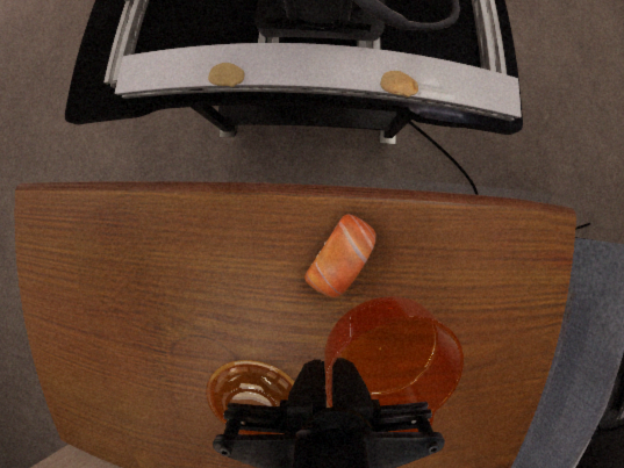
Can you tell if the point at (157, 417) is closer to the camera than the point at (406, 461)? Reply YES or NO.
NO.
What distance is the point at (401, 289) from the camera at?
~23.4 centimetres.
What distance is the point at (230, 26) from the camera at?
~25.6 centimetres.
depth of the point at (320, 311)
~23.8 centimetres.
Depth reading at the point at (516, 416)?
~24.4 centimetres.
